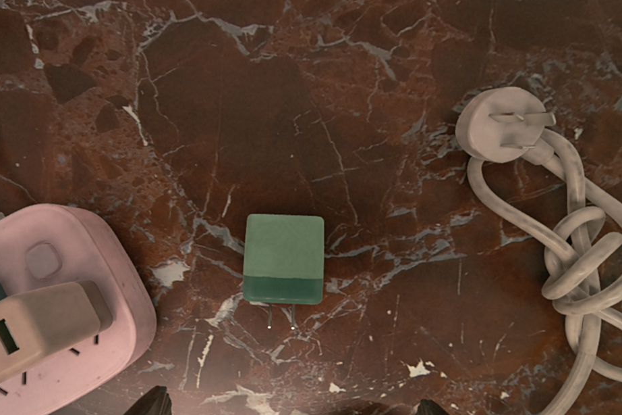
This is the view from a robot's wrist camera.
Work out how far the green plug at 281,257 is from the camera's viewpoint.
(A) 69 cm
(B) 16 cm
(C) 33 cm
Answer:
B
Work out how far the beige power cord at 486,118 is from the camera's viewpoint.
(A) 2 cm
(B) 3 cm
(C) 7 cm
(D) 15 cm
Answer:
D
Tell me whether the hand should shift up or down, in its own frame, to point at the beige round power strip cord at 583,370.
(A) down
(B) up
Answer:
A
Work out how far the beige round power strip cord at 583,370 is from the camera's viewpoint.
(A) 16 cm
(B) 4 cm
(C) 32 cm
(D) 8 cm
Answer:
A
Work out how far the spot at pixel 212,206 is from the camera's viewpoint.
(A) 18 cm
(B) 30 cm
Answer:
A
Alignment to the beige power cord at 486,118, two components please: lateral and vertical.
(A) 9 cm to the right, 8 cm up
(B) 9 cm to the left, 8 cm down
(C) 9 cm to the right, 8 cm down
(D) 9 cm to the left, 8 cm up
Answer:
A
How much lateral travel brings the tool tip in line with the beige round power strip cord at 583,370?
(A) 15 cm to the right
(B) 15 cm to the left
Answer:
A
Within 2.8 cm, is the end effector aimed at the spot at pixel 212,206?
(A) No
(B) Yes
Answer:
A
